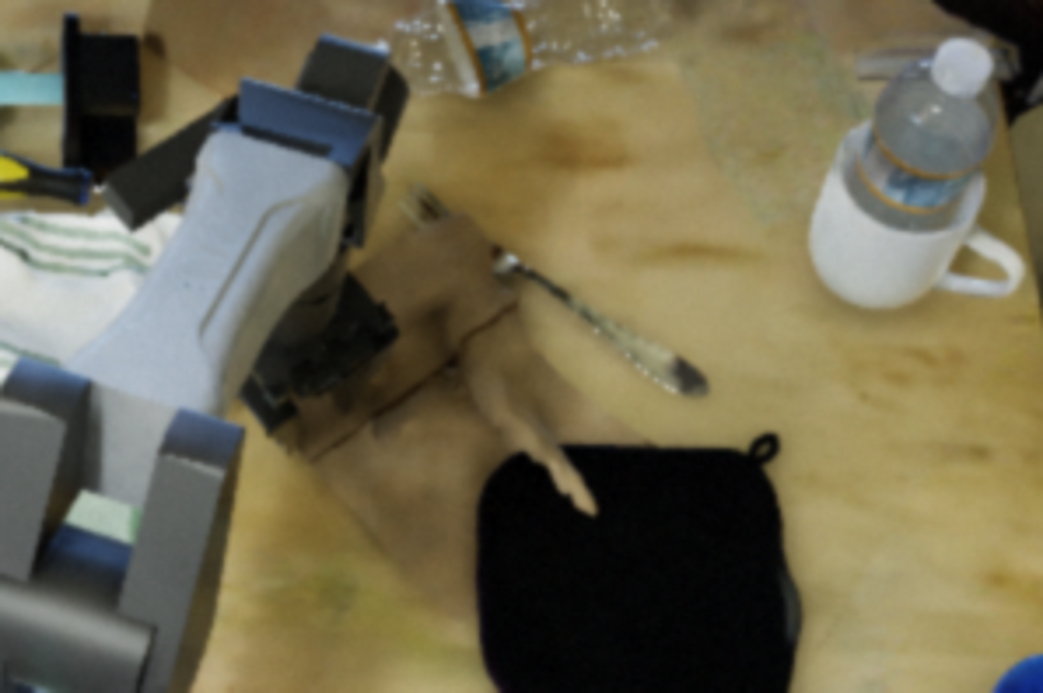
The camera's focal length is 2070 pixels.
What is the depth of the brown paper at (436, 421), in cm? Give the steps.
Actual size ≈ 14.5 cm
Opposite edges: (343, 500), (531, 342)
Size in pixels = √((531 − 343)² + (500 − 342)²) = 246 px
Distance = focal length × actual size ÷ size in pixels = 2070 × 14.5 ÷ 246 = 122.0 cm
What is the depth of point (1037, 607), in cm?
111.8
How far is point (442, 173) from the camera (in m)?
1.269
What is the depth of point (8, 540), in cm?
75.8
